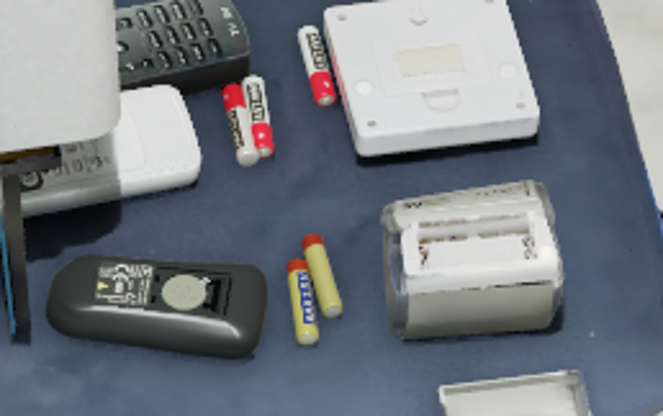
| the black glucose meter at pixel <229, 312> range from camera | 2.36 m |
| the white square box at pixel <386, 55> depth from viewpoint | 2.45 m |
| pixel <88, 381> depth estimate | 2.36 m |
| the black remote control at pixel <160, 47> z distance from camera | 2.45 m |
| the clear plastic lid at pixel <474, 407> observed depth | 2.35 m |
| the gold battery at pixel <327, 278> depth value | 2.38 m |
| pixel <194, 337> camera range | 2.35 m |
| viewer distance to pixel <435, 8> | 2.47 m |
